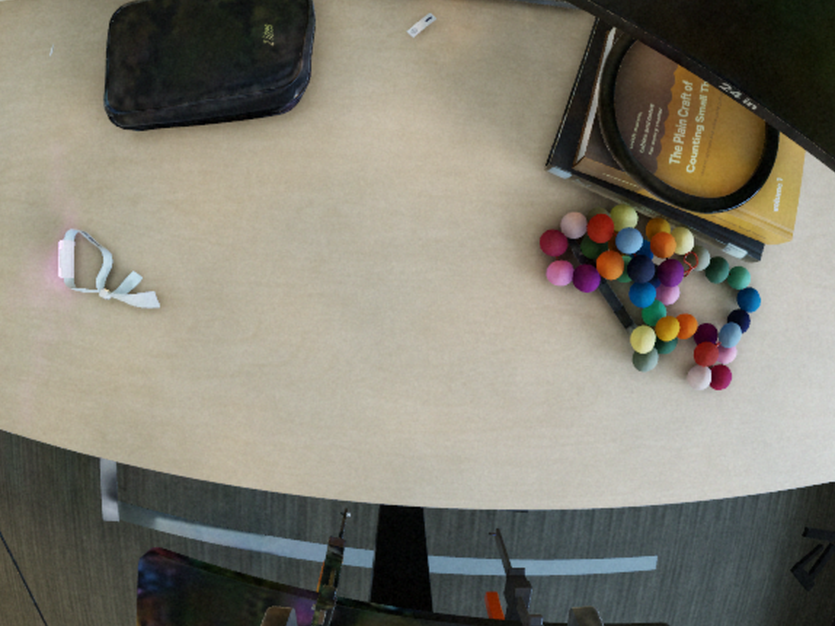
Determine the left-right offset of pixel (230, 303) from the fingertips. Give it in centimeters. It comes to 20.1 centimetres left.
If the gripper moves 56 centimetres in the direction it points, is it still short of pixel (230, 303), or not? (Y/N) N
